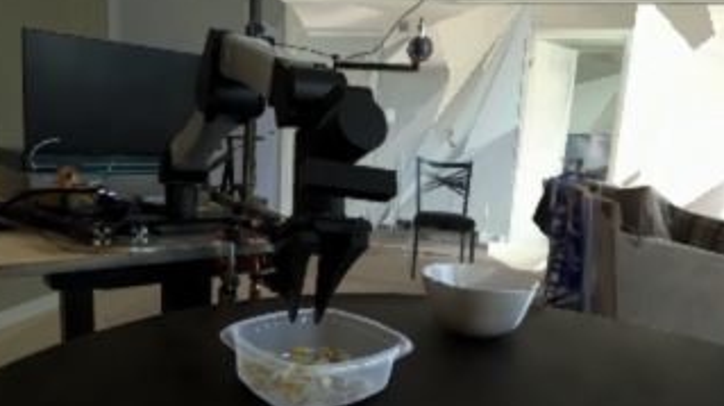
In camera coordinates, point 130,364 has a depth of 24 in.
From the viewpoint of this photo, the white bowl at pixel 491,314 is 29 in away.
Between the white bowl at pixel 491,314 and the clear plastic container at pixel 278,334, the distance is 11 in.
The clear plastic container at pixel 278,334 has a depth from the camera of 26 in.
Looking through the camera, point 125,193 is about 52 in away.
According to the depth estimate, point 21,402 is 20 in from the camera.
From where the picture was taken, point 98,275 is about 37 in away.
